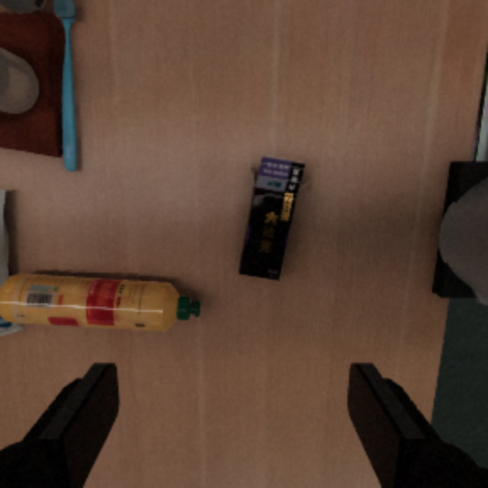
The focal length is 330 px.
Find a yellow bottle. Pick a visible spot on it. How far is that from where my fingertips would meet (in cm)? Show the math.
Where the fingertips would meet: at (233, 375), depth: about 12.9 cm
Yellow bottle: at (33, 300), depth: about 38.2 cm
Ahead = object depth - fingertip depth = 38.2 - 12.9 = 25.3 cm
Right of the fingertips: about -23.3 cm
Down from the fingertips: about 1.4 cm
Straight-line distance = sqrt(ahead^2 + right^2 + down^2) = sqrt(25.3^2 + (-23.3)^2 + 1.4^2) = 34.4 cm
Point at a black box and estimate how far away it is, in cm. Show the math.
Position in the image: (260, 236)
Edge pixels: (264, 277), (284, 157)
Apparent span = sqrt((284 - 264)^2 + (277 - 157)^2) = 122 px
Actual span: about 14.3 cm
Distance from the camera = focal length * actual span / apparent span = 330 * 14.3 / 122 = 38.7 cm
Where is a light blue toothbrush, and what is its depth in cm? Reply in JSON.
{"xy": [68, 129], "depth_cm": 38.6}
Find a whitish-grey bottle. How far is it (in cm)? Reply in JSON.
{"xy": [2, 77], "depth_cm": 32.1}
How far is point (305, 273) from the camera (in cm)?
44.0
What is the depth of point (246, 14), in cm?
37.1
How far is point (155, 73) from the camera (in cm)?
38.4
